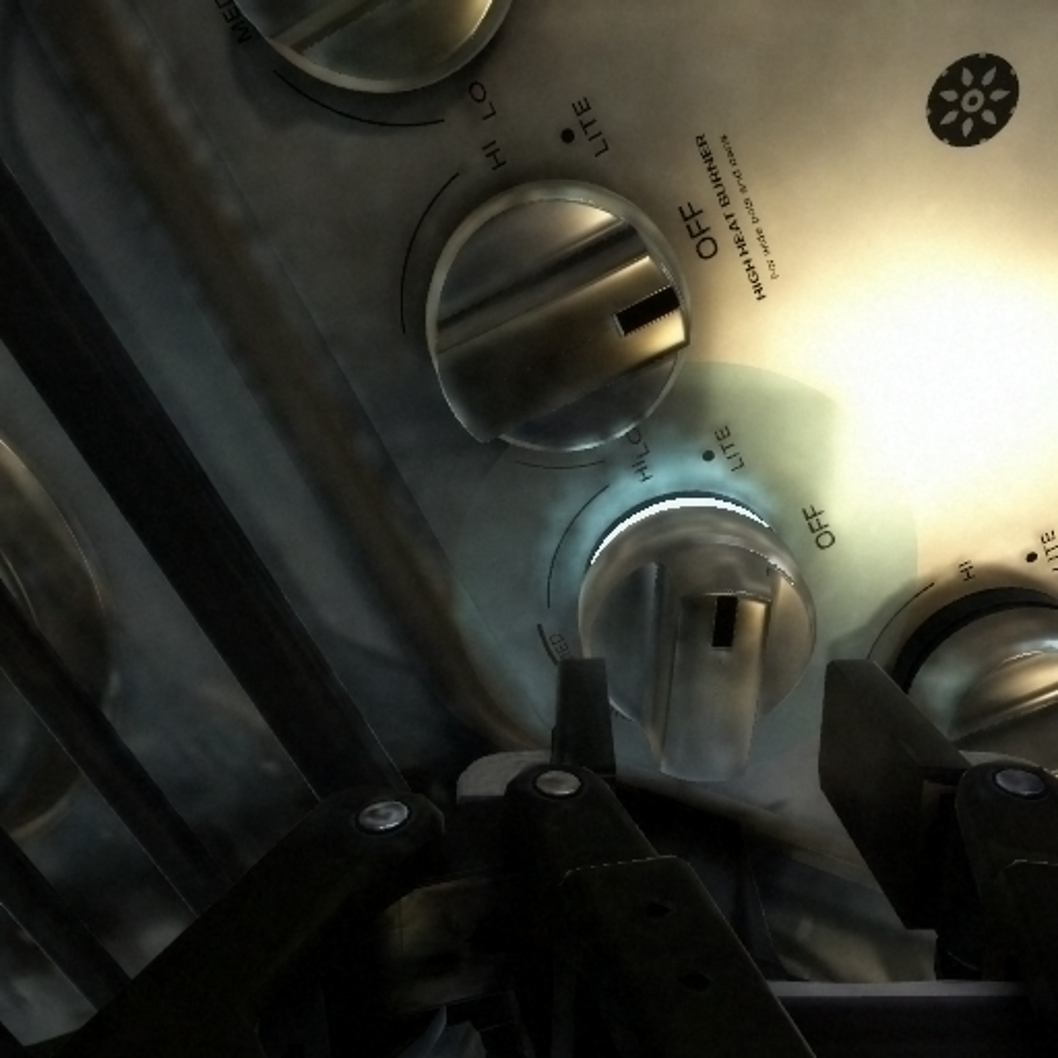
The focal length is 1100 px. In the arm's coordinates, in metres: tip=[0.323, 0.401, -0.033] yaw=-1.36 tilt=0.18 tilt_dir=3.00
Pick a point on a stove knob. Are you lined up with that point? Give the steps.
Stove knob: at (678, 672)
Going straight down, the gripper lands at: (704, 669)
Gap right in the picture ≈ -0.004 m
Gap up in the picture ≈ 0.000 m
Picture right, in the arm's axes = (cos(yaw), sin(yaw)) = (cos(-1.36), sin(-1.36)) = (0.209, -0.978)
Picture up, in the arm's axes = (-sin(yaw), cos(yaw)) = (0.978, 0.209)
Move = gap right × picture right + gap up × picture up = -0.004 × (0.209, -0.978) + 0.000 × (0.978, 0.209) = (-0.001, 0.004) m
Target = tip + move = (0.323, 0.401) + (-0.001, 0.004) = (0.322, 0.405) m
Distance to move = √((-0.001)² + 0.004²) = 0.004 m
Lined up (within 0.02 m)? 0.004 < 0.02, so yes
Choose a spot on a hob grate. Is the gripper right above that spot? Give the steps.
Hob grate: at (85, 352)
Going straight down, the gripper lands at: (704, 669)
Gap right in the picture ≈ -0.098 m
Gap up in the picture ≈ 0.049 m
Picture right, in the arm's axes = (cos(yaw), sin(yaw)) = (cos(-1.36), sin(-1.36)) = (0.209, -0.978)
Picture up, in the arm's axes = (-sin(yaw), cos(yaw)) = (0.978, 0.209)
Move = gap right × picture right + gap up × picture up = -0.098 × (0.209, -0.978) + 0.049 × (0.978, 0.209) = (0.027, 0.106) m
Target = tip + move = (0.323, 0.401) + (0.027, 0.106) = (0.350, 0.507) m
Distance to move = √(0.027² + 0.106²) = 0.109 m
Lined up (within 0.02 m)? 0.109 ≥ 0.02, so no
